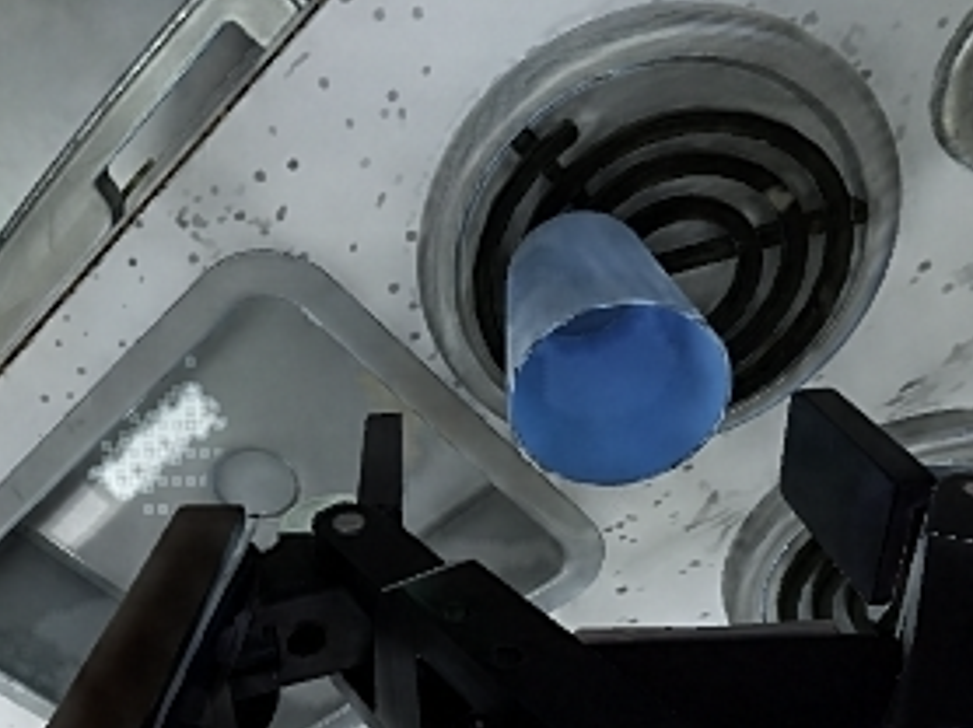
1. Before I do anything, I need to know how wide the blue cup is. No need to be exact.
5 centimetres
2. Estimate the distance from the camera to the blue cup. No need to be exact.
23 centimetres
